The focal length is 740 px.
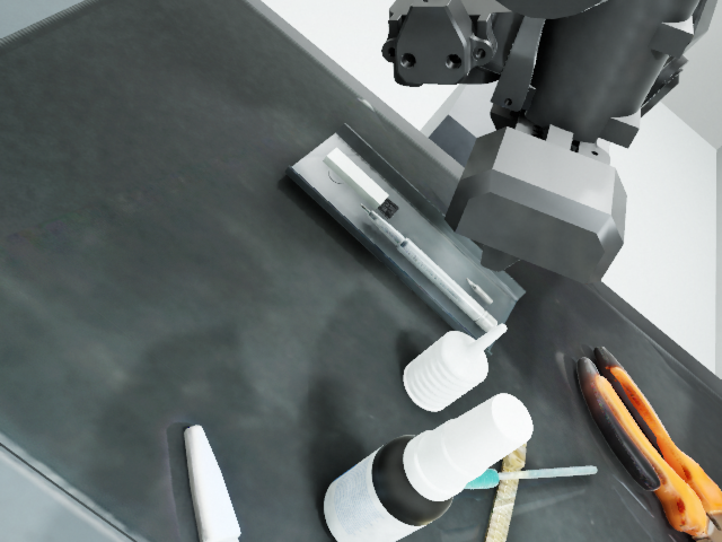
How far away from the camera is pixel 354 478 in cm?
29.3

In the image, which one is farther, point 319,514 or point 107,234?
point 107,234

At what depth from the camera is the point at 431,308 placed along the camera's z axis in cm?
41.7

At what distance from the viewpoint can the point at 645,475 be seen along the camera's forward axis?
0.419 metres

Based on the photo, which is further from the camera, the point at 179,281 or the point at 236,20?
the point at 236,20

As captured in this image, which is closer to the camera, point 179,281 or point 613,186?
point 613,186

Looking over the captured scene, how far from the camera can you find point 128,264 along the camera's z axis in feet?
1.074

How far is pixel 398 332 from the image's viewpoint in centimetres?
39.3

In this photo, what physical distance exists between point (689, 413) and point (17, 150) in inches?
17.11

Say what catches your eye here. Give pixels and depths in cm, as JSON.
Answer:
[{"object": "dark spray bottle", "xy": [379, 481], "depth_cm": 27.7}, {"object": "white spray bottle cap", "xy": [485, 436], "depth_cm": 24.5}, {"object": "silver precision screwdriver", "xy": [482, 317], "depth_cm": 42.0}, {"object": "teal swab stick", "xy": [482, 481], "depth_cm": 35.3}, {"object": "gold bracelet watch", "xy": [499, 514], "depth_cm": 35.6}, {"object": "orange handled pliers", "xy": [683, 475], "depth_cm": 43.6}]

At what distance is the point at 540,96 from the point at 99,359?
0.207 m

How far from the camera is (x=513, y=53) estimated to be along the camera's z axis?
0.291 meters

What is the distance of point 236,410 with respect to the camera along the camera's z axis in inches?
12.43

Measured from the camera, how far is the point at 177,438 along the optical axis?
0.967 feet

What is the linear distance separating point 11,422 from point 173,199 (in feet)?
0.446

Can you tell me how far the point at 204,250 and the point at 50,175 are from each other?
76 millimetres

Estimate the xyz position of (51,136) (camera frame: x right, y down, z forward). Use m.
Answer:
(-0.144, -0.063, 0.344)

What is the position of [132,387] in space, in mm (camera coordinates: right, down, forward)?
(-92, 47, 297)
